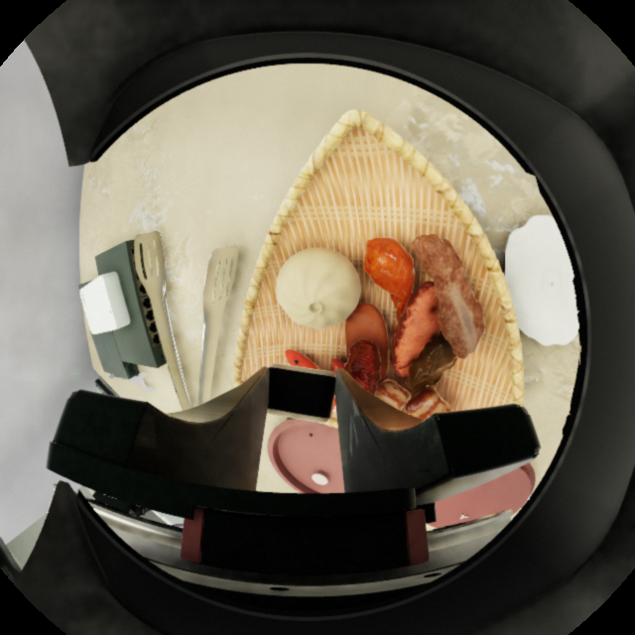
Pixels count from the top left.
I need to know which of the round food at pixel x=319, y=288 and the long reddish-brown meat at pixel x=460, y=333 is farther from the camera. round food
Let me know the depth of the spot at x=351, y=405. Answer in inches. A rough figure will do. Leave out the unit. 4
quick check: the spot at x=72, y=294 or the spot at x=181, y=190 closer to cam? spot at x=181, y=190
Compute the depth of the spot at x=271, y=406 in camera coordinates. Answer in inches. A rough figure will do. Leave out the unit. 6
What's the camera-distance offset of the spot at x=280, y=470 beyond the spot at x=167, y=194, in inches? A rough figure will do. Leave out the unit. 2
